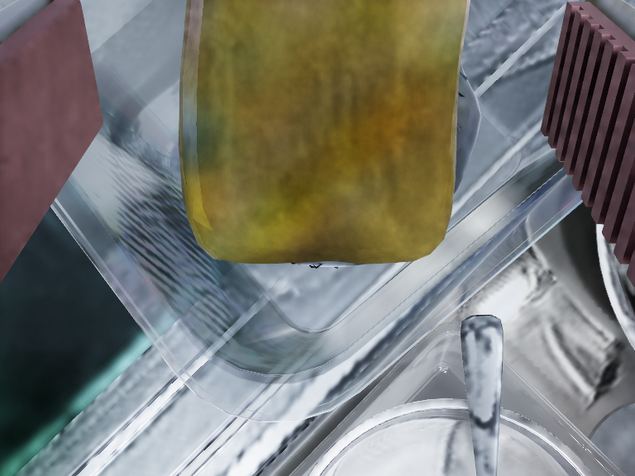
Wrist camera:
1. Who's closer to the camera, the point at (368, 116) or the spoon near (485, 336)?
point at (368, 116)
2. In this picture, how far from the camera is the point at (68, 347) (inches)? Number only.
7.5
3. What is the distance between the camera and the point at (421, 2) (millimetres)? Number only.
128
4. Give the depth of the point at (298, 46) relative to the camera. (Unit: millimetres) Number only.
132
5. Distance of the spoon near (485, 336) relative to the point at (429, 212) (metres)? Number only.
0.157
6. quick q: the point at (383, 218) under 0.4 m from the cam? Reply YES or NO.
YES
